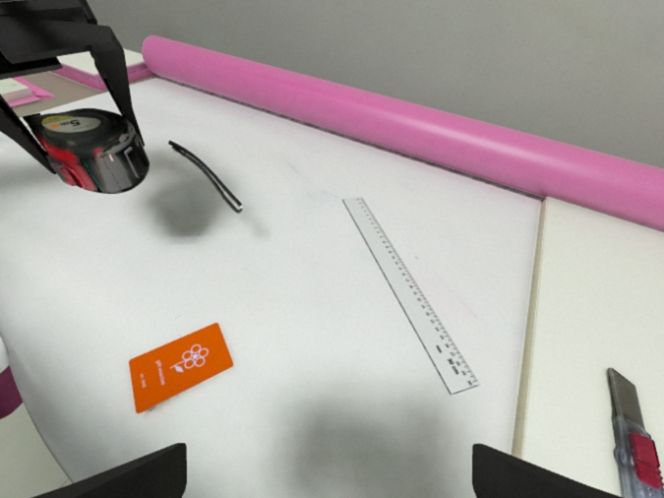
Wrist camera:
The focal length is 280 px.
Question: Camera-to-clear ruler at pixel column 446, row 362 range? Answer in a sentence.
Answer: The clear ruler at pixel column 446, row 362 has a depth from the camera of 0.281 metres.

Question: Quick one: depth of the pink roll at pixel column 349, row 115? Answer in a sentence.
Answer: The pink roll at pixel column 349, row 115 appears at a camera distance of 0.552 metres.

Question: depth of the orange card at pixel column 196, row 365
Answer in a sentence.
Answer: Seen from the camera, the orange card at pixel column 196, row 365 lies at a depth of 0.263 metres.

